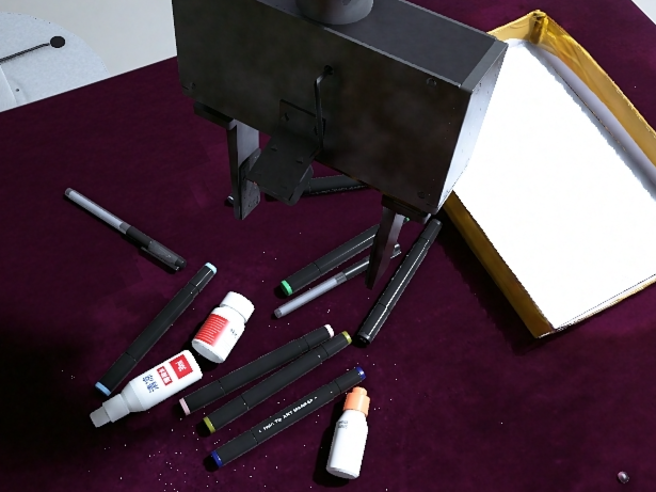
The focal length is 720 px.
- Which is nearest the camera out of the point at <605, 193> and the black thick marker at <367, 336>?
- the black thick marker at <367, 336>
- I want to know how far the black art marker at <189, 294> is from the camera. Use metres.
- 0.660 m
- Could you estimate how far the white bottle at <157, 391> is from the camera? Use metres.
- 0.606 m
- Find the distance between the grey pen at <292, 304> and the camera. Use metres.
- 0.670 m
- Give an estimate of the distance between the black art marker at <189, 294> and the grey pen at <292, 304>. Use metres.
- 0.095 m
- Guess how far the point at <300, 179> is from the lens. Use metres.
- 0.376 m
- Give me the range from the camera to the point at <262, 6>. Use metres.
- 0.340 m
- Say the depth of the point at <418, 170>. Use metres.
- 0.358 m
